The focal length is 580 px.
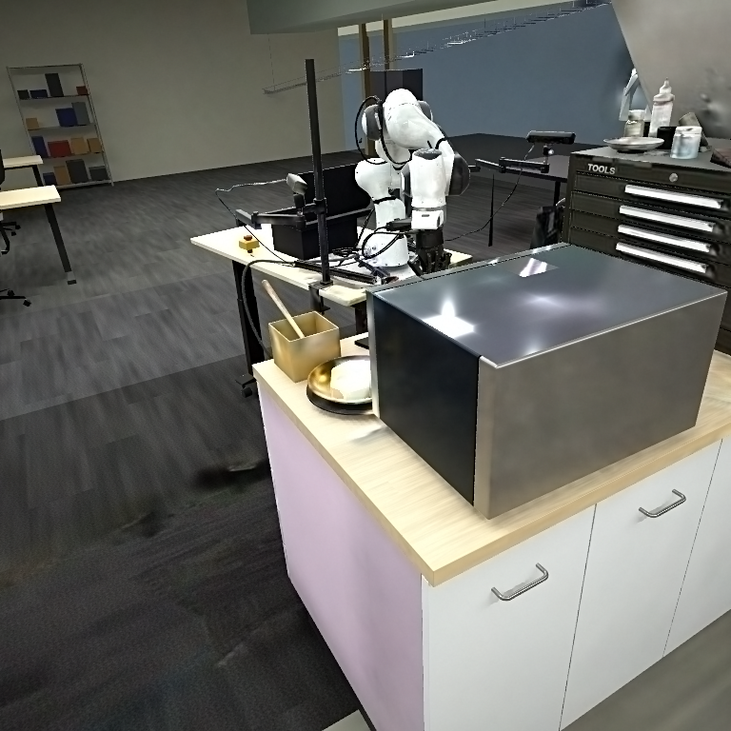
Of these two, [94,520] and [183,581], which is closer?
[183,581]

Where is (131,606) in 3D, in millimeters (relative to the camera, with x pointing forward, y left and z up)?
(1930, 776, -801)

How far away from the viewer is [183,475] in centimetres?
254.6

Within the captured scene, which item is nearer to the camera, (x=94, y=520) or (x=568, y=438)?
(x=568, y=438)

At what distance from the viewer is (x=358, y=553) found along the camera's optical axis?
3.829 ft

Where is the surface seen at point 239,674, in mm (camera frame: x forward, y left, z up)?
(1692, 367, -899)

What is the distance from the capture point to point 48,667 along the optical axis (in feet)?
5.729

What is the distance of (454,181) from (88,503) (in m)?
1.960

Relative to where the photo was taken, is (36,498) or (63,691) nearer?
(63,691)

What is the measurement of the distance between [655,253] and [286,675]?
1541mm

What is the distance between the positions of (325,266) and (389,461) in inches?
46.93

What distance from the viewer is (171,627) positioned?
1.848 m

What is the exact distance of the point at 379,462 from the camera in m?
1.108

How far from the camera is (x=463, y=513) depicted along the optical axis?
3.183ft

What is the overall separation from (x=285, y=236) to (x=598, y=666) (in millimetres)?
1924

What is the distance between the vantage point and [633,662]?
1.452m

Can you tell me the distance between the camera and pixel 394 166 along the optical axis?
2.046m
